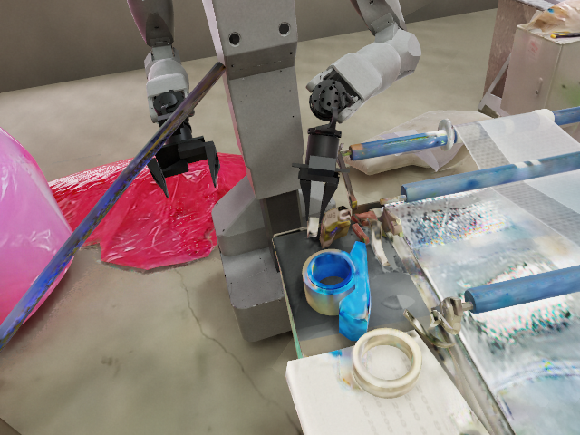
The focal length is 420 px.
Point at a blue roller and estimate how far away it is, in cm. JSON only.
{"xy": [445, 188], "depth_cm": 80.8}
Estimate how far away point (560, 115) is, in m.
0.996
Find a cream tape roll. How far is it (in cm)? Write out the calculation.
Position in the image: (414, 358)
Edge pixels: (352, 363), (422, 363)
Apparent span = 422 - 352 = 70 px
Real span ≈ 9.6 cm
Distance = focal length * real span / apparent span = 420 * 9.6 / 70 = 57.6 cm
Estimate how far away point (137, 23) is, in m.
1.127
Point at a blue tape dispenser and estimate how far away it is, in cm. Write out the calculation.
Position in the image: (334, 299)
Edge pixels: (305, 295), (369, 289)
Apparent span = sqrt((369 - 305)^2 + (295 - 289)^2) = 64 px
Real span ≈ 11.3 cm
Distance = focal length * real span / apparent span = 420 * 11.3 / 64 = 74.2 cm
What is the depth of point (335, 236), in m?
0.855
